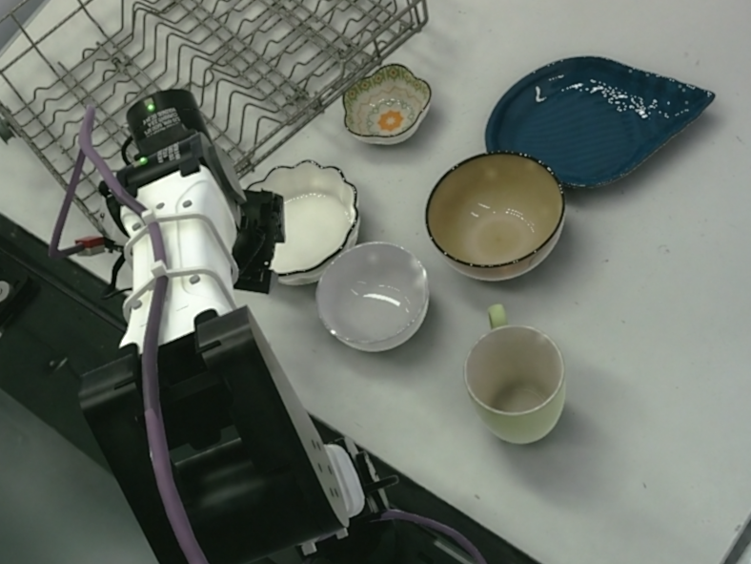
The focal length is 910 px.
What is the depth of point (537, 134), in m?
0.949
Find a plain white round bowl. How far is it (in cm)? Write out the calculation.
Position in the image: (375, 275)
Endpoints: (315, 296), (427, 296)
Apparent size = 427 - 315 = 112 px
Real size ≈ 11.1 cm
Depth = focal length * real size / apparent size = 910 * 11.1 / 112 = 90.2 cm
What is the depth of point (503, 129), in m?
0.955
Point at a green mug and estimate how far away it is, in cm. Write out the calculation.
Position in the image: (508, 374)
Endpoints: (491, 431), (539, 329)
Apparent size = sqrt((539 - 491)^2 + (431 - 329)^2) = 113 px
Real size ≈ 9.6 cm
Depth = focal length * real size / apparent size = 910 * 9.6 / 113 = 77.3 cm
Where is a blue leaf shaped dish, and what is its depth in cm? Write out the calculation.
Position in the image: (611, 118)
Endpoints: (502, 95), (663, 145)
Apparent size = sqrt((663 - 502)^2 + (145 - 95)^2) = 169 px
Real size ≈ 17.4 cm
Depth = focal length * real size / apparent size = 910 * 17.4 / 169 = 93.7 cm
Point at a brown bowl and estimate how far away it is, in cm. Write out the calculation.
Position in the image: (519, 206)
Endpoints: (425, 215), (565, 215)
Apparent size = 565 - 425 = 140 px
Real size ≈ 13.2 cm
Depth = focal length * real size / apparent size = 910 * 13.2 / 140 = 85.8 cm
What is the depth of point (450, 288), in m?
0.914
